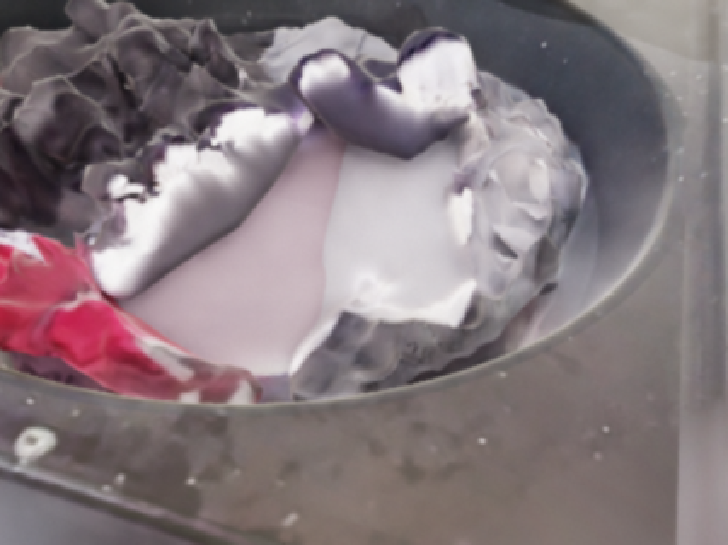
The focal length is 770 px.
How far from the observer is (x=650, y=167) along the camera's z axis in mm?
431

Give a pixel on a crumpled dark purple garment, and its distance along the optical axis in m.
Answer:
[416,91], 0.444 m

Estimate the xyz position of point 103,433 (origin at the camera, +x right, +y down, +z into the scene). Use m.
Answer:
(-0.087, 0.053, 0.255)

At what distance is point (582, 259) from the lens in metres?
0.482

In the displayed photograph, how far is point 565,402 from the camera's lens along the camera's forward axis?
27.4cm

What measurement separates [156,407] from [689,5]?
1.551 ft

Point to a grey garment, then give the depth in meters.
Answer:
[404, 246], 0.455 meters

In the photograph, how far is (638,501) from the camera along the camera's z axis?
246 mm

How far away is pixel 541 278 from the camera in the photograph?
16.39 inches

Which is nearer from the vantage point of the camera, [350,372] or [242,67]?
[350,372]

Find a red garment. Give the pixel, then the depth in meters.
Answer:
(60, 286), 0.389 meters

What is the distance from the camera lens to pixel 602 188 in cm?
48.5

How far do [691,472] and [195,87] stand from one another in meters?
0.351

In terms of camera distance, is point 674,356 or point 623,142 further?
point 623,142

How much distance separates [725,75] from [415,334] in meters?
0.247

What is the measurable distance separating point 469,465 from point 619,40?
0.349 m

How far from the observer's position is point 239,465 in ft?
0.815

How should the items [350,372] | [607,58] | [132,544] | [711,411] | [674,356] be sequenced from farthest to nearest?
[607,58] → [350,372] → [674,356] → [711,411] → [132,544]

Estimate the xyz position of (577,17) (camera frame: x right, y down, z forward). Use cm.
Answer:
(14.6, -17.5, 52.3)

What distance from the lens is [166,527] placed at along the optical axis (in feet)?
0.766
